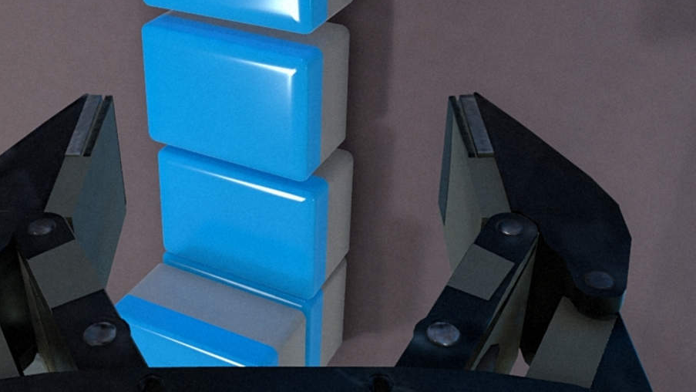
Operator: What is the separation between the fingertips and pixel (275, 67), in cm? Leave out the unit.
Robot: 4.5
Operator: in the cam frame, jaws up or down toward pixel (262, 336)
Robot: down
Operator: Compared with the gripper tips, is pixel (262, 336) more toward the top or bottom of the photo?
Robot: bottom
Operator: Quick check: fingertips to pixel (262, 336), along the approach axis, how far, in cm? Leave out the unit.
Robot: 2.3
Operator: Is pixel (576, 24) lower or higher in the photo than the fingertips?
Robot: higher
